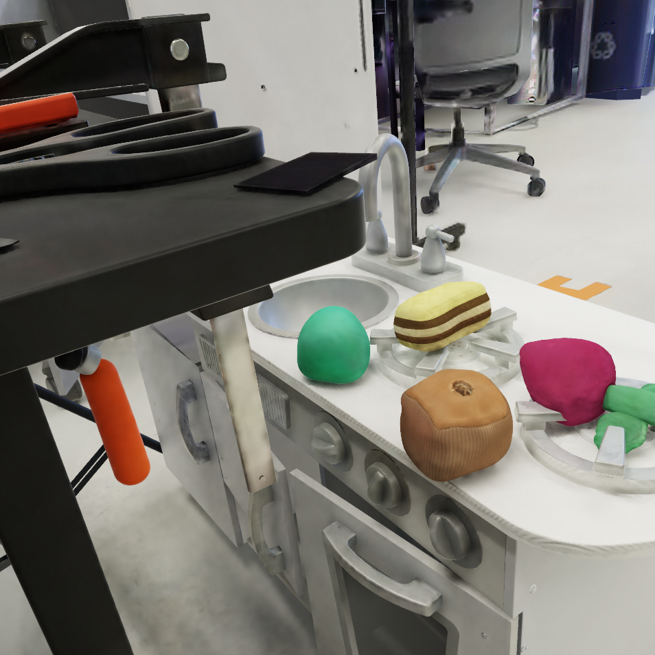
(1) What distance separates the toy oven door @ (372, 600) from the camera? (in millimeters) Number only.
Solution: 636
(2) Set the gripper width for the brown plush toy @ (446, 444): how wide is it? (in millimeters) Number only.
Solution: 78
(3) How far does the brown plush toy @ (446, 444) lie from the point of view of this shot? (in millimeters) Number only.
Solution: 437
